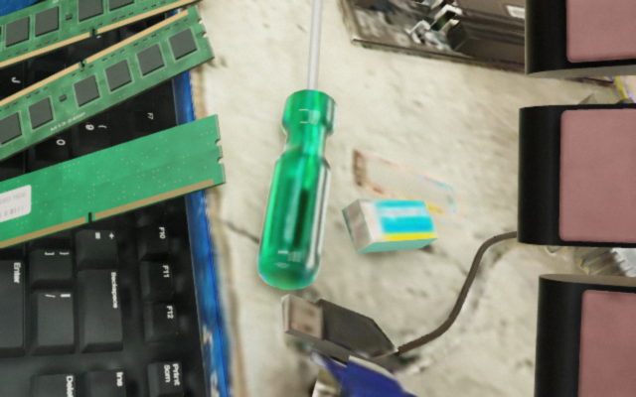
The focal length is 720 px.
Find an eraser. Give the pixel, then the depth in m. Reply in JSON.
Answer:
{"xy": [372, 220], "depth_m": 0.286}

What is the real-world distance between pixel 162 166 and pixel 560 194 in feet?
0.58

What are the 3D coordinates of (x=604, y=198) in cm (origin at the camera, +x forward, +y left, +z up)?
(12.7, -5.1, 0.0)

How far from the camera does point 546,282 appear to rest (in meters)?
0.13

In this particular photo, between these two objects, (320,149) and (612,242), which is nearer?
(612,242)

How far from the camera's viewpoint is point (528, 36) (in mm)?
135

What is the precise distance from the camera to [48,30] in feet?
1.05

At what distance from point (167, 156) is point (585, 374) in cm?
18.7

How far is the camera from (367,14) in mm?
363

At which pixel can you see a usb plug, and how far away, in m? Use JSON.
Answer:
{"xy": [301, 315], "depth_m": 0.250}

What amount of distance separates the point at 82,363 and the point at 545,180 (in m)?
0.23

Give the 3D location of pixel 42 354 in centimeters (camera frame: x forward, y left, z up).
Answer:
(29.3, 11.2, -6.4)

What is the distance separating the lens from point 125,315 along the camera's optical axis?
1.037 ft

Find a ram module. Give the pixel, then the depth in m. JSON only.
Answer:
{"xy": [175, 169], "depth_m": 0.270}

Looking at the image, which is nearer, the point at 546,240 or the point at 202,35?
the point at 546,240

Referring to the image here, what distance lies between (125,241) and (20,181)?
2.36 inches

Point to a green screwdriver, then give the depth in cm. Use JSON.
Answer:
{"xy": [293, 183], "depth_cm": 26.5}

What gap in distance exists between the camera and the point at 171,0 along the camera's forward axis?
12.12 inches

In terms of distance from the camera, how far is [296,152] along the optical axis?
273mm

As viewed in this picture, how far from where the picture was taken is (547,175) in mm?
133

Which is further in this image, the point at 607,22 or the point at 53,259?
the point at 53,259
